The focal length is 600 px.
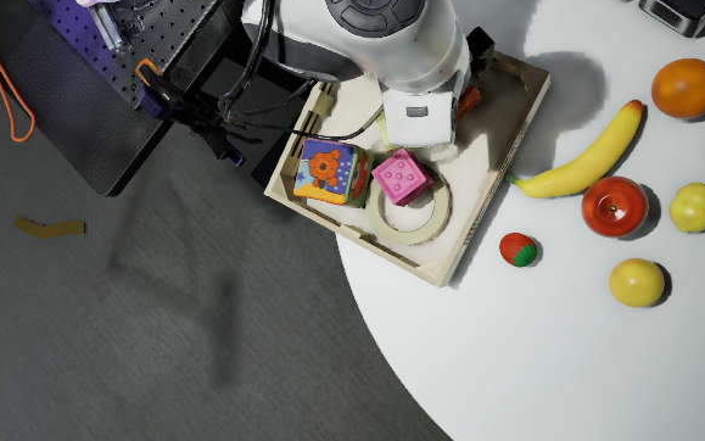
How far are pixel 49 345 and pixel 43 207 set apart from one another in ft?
1.483

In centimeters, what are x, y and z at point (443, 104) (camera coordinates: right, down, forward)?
(8.3, -10.5, 54.5)

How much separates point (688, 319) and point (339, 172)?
18.17 inches

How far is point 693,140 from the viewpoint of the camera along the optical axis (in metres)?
0.719

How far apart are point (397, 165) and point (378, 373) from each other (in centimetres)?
95.2

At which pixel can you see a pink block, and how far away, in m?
(403, 185), 0.761 m

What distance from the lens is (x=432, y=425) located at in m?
1.535

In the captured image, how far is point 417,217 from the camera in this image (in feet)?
2.697

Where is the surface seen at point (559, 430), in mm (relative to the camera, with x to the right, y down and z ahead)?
(263, 267, 757)

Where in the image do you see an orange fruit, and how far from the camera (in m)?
(694, 98), 0.662 m

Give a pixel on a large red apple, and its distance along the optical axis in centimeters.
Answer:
(615, 207), 68.0 centimeters

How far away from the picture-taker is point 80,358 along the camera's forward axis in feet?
6.313

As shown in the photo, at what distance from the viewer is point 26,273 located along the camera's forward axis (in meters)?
2.014

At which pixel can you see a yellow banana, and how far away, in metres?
(564, 182), 0.726 metres

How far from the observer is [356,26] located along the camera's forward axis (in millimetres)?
423

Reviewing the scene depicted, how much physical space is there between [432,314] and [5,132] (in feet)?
6.071

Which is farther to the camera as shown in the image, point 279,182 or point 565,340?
point 279,182

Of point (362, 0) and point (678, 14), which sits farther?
point (678, 14)

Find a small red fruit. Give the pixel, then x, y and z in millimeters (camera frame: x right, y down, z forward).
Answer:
(524, 256), at (213, 44, 741)

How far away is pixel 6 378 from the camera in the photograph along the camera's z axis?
6.650 ft

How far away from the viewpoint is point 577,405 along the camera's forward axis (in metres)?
0.751

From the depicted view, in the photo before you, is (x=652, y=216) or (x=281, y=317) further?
(x=281, y=317)
